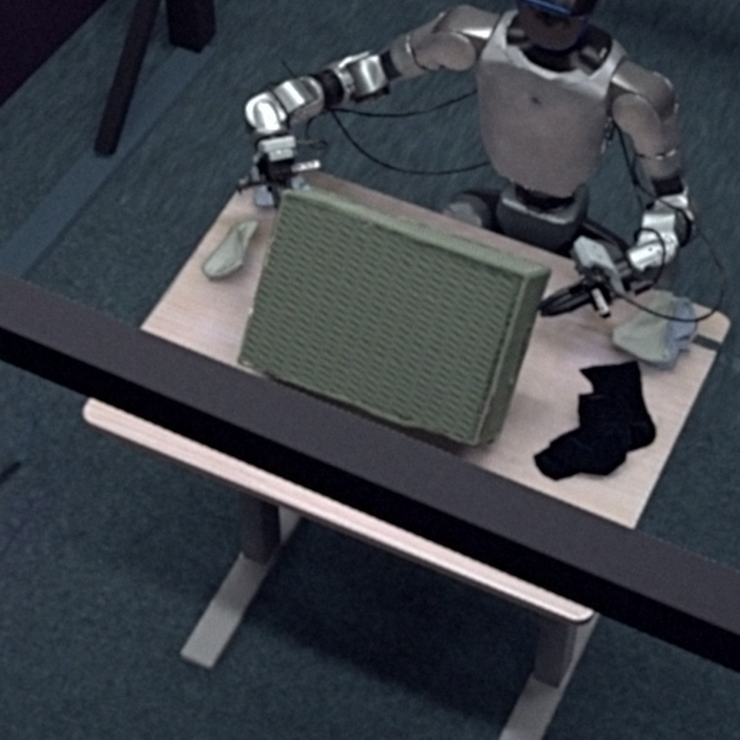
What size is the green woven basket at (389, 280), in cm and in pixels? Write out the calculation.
True size ≈ 39.3 cm
Opposite edges: (261, 273), (523, 361)
Size in the image = √((523 − 261)² + (361 − 273)²) = 276 px
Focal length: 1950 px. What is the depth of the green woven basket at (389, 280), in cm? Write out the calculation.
Distance from the camera = focal length × true size ÷ size in the image = 1950 × 39.3 ÷ 276 = 277.7 cm
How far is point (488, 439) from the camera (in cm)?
274.9
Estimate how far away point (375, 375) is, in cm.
274.4
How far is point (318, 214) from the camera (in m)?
2.757
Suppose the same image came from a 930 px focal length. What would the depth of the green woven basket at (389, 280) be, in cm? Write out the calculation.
Distance from the camera = focal length × true size ÷ size in the image = 930 × 39.3 ÷ 276 = 132.4 cm
